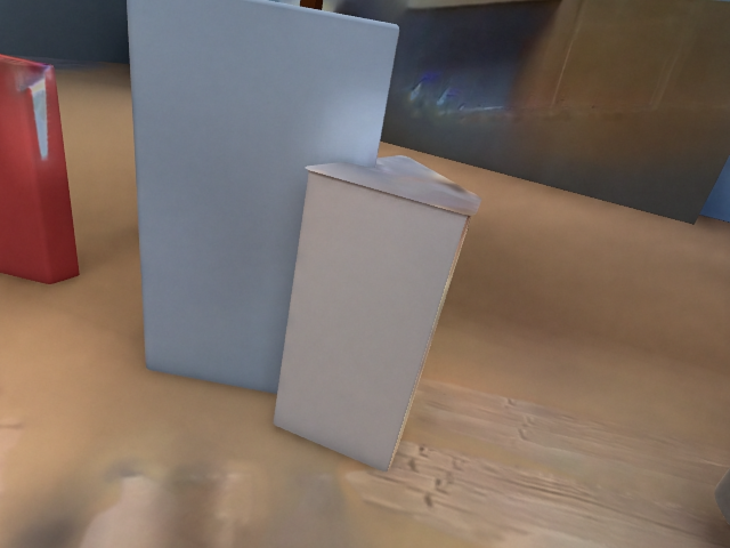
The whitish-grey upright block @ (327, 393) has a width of 5.3 inches.
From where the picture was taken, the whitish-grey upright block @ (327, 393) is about 17.3 inches away.
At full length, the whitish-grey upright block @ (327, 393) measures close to 12.1 inches.
